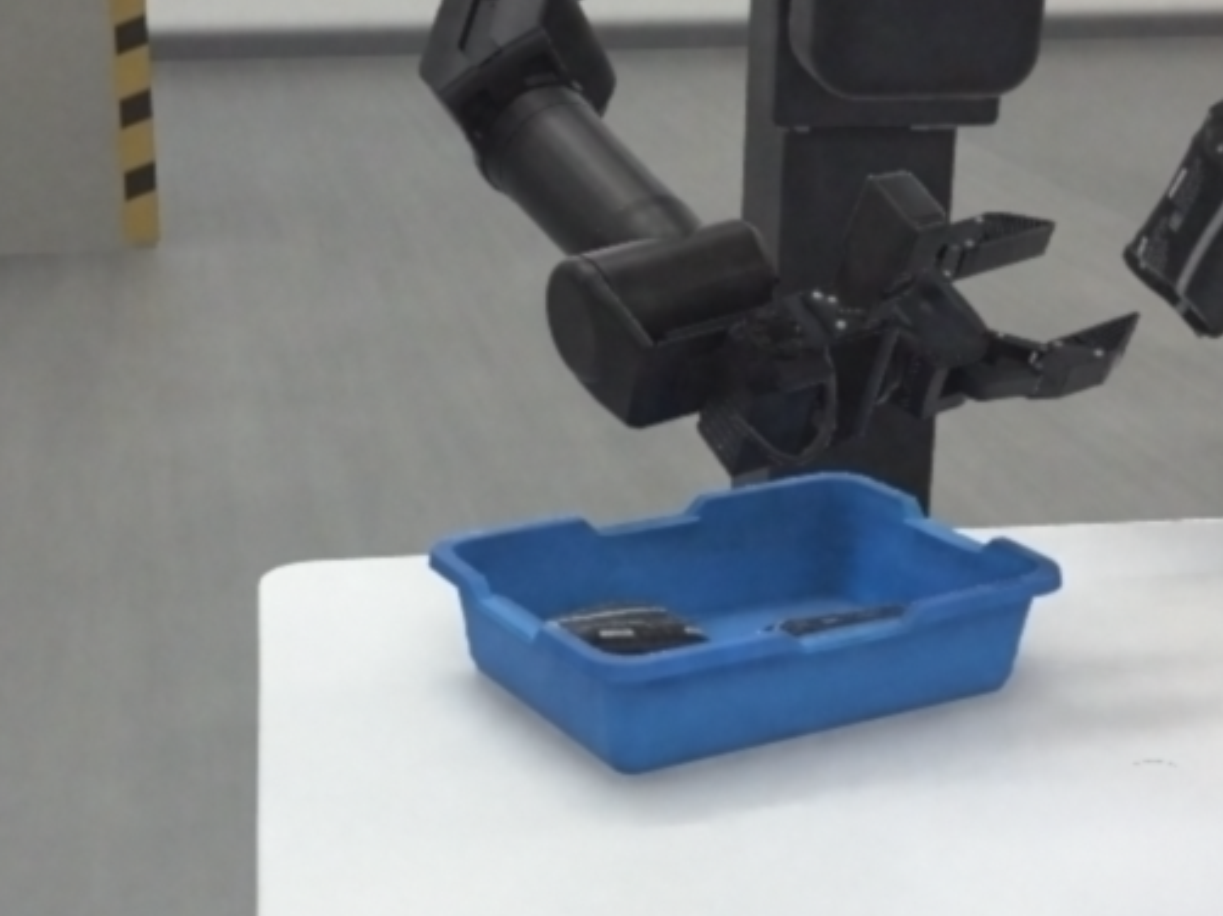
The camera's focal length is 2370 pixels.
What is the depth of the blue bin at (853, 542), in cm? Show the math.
True size ≈ 34.9 cm
Opposite edges: (475, 666), (1060, 567)
Size in pixels = √((1060 − 475)² + (666 − 567)²) = 593 px
Depth = focal length × true size / size in pixels = 2370 × 34.9 / 593 = 139.5 cm
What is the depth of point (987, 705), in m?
1.40
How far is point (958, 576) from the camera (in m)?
1.46
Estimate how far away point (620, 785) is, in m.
1.29
